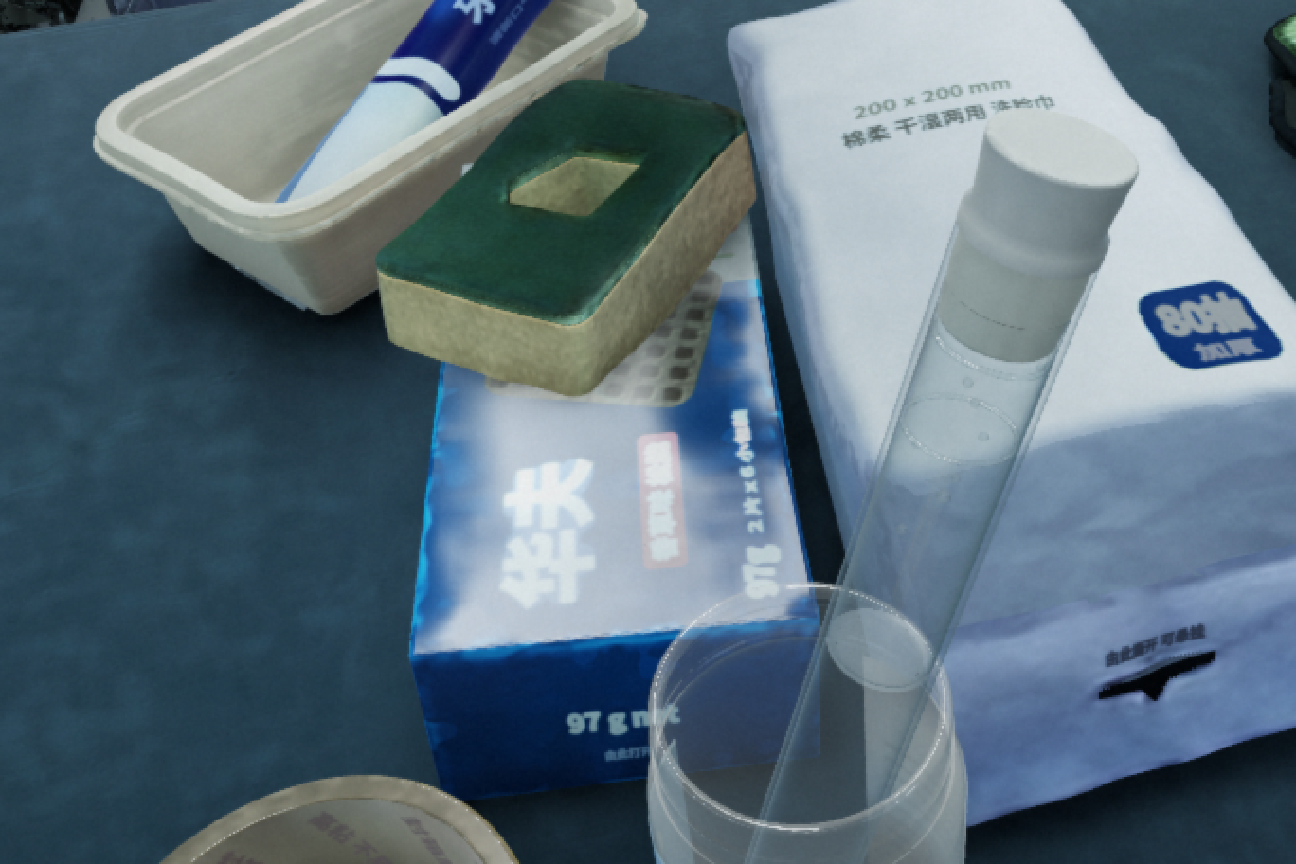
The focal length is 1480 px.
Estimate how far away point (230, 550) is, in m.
0.44
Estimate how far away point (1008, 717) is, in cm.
33.3
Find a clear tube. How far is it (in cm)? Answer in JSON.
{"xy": [864, 639], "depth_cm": 23.2}
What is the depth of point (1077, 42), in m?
0.45
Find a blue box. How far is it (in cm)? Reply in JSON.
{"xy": [559, 607], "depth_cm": 34.2}
